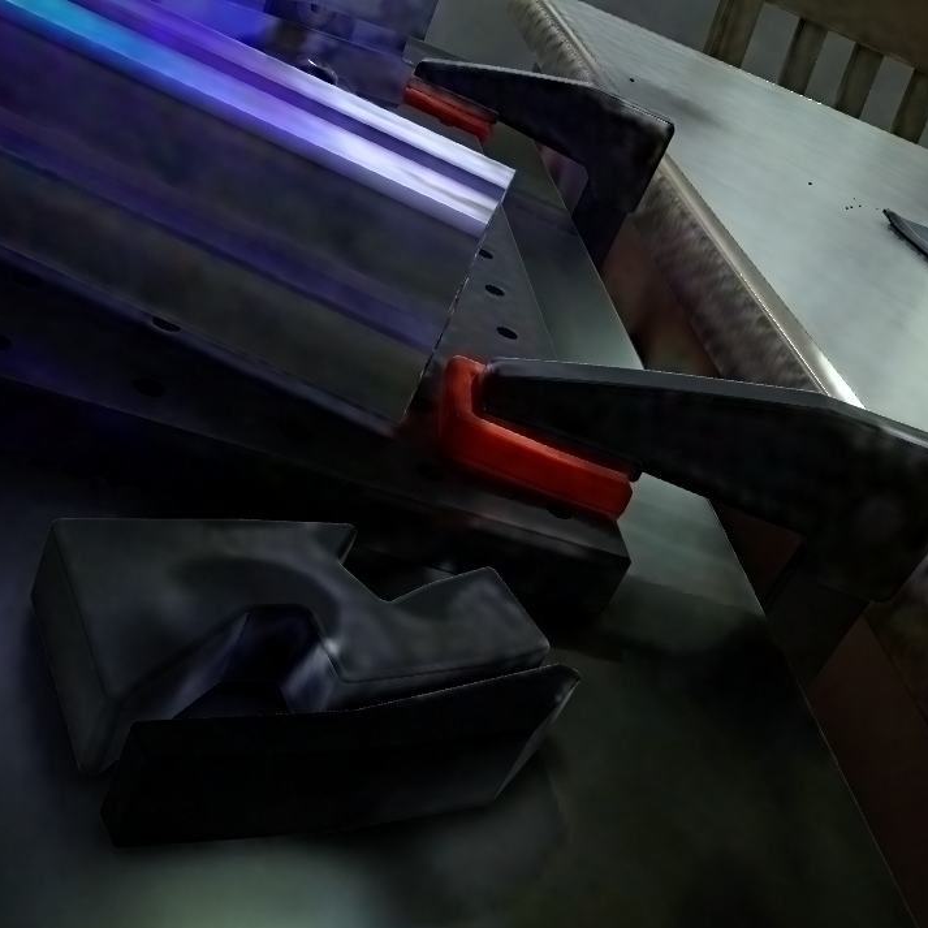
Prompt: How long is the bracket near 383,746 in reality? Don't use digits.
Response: sixty-nine millimetres

